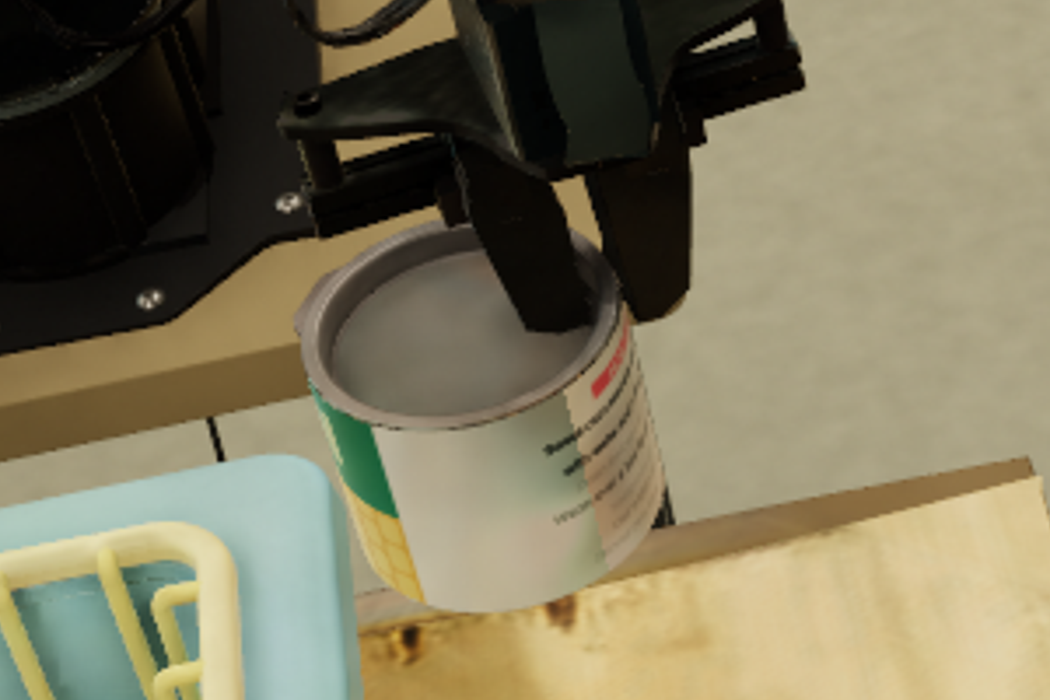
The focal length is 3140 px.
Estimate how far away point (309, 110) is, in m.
0.587
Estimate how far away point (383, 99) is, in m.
0.589
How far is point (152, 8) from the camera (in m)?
0.924
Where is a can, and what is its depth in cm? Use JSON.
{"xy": [526, 474], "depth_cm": 62.2}
